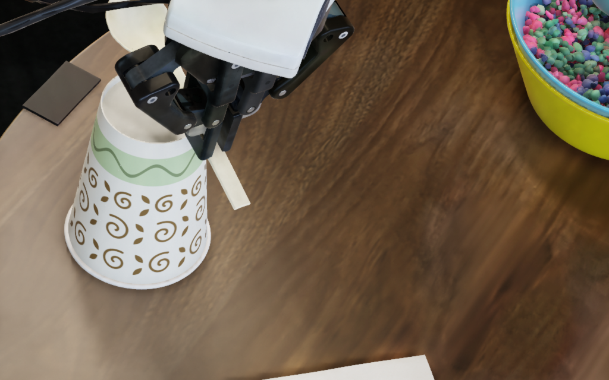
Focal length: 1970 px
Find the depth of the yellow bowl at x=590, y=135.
Roughly 1.25 m
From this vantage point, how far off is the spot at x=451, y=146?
Roughly 1.27 m
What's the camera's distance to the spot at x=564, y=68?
Roughly 1.28 m
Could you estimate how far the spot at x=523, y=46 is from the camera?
Roughly 1.24 m
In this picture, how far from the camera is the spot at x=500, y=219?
Roughly 1.24 m
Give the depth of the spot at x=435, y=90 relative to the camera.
Roughly 1.30 m
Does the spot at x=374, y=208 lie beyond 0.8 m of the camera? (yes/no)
Yes
